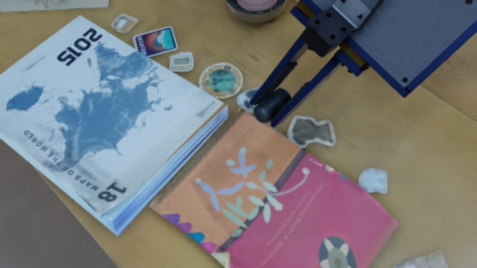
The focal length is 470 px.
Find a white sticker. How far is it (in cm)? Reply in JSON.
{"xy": [380, 179], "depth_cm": 55.6}
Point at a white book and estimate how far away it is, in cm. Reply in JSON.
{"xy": [109, 128], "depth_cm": 58.5}
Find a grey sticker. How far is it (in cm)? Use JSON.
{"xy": [298, 134], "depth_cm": 59.6}
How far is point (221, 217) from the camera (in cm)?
53.0
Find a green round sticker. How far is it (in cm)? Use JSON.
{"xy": [230, 84], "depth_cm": 64.5}
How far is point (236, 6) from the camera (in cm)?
67.4
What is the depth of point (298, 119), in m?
0.61
